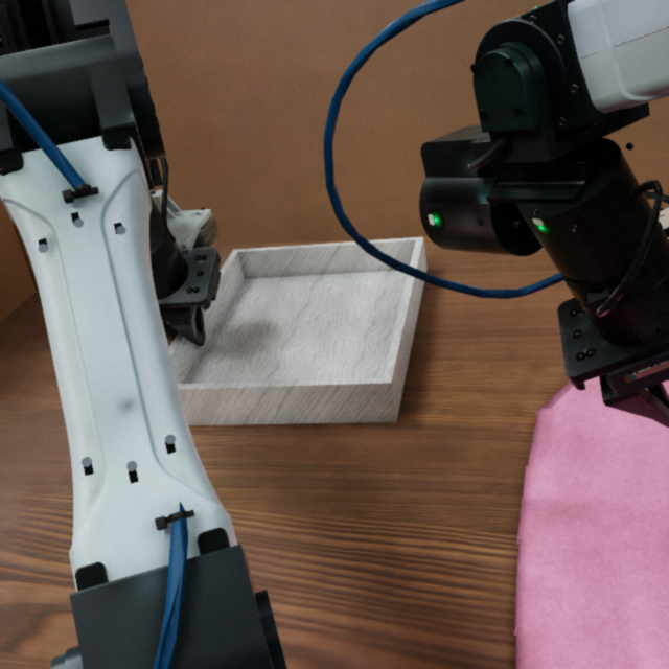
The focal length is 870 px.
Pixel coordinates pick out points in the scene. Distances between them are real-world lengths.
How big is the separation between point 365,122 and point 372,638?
2.076 feet

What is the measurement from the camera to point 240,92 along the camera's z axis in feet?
3.341

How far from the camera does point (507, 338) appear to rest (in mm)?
818

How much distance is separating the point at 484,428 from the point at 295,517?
0.172 meters

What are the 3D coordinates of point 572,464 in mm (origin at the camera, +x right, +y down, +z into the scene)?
(174, 95, 637)

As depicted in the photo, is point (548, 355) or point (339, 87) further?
point (548, 355)

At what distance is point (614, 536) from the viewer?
0.568 meters

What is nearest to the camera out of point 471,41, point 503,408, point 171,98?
point 503,408

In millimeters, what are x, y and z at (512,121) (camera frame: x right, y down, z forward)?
(83, -99, 406)

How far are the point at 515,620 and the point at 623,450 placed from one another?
0.182 metres

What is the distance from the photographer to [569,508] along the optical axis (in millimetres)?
598

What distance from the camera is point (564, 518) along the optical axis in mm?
589

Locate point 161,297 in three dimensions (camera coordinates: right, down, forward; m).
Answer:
(-0.154, -0.033, 0.776)

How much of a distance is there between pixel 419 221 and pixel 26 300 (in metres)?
0.487

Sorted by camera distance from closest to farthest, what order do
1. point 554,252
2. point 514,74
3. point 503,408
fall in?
point 514,74 < point 554,252 < point 503,408

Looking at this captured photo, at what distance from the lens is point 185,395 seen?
75.0 centimetres

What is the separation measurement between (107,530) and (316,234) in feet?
2.547

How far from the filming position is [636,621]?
1.663ft

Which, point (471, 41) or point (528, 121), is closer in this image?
point (528, 121)

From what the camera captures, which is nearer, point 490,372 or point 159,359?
point 159,359

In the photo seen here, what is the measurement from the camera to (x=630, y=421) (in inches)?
26.42

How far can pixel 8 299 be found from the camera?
103.5 centimetres

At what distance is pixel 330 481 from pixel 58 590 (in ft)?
0.690
